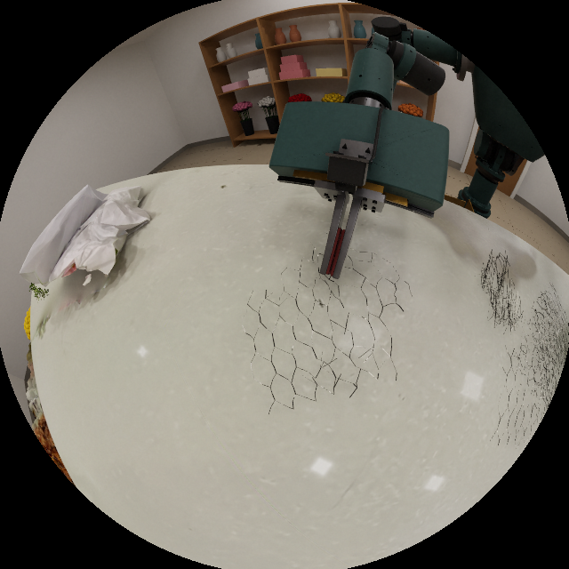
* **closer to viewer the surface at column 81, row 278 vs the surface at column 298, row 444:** the surface at column 298, row 444
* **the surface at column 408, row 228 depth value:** 208 mm
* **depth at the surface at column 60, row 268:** 180 mm
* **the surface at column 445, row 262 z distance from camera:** 176 mm
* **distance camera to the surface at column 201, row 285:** 212 mm
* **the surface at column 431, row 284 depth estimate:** 167 mm
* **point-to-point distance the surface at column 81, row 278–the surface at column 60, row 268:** 147 mm
